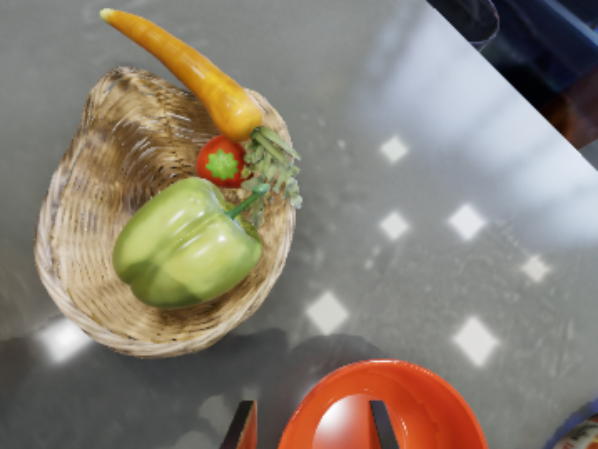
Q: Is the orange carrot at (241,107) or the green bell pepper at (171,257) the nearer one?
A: green bell pepper
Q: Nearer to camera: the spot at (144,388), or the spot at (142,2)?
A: spot at (144,388)
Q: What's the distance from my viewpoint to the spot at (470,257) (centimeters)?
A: 29.6
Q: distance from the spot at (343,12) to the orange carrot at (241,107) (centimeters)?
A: 29.7
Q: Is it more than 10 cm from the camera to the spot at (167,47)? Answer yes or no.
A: yes
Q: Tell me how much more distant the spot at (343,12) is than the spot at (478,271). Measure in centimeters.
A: 11.1
